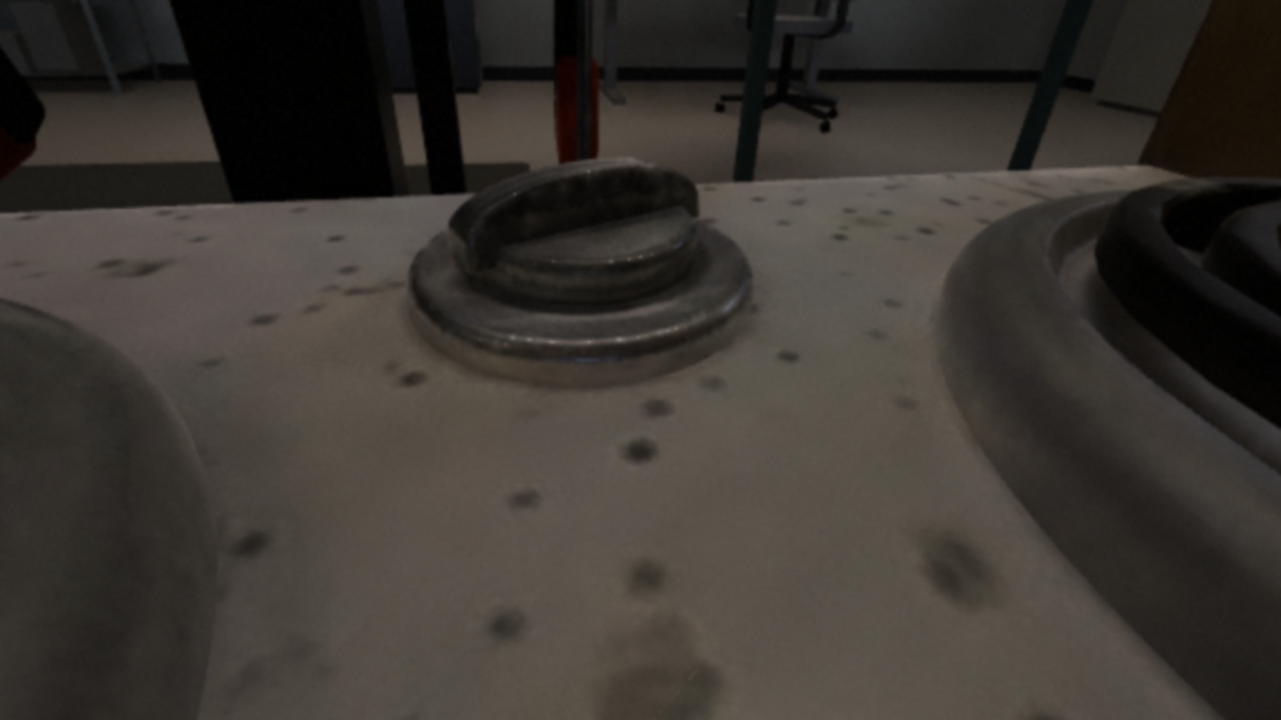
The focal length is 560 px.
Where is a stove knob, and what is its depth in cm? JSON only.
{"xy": [640, 252], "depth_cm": 7.5}
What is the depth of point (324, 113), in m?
0.274
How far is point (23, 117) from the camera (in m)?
0.259
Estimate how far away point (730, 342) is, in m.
0.077
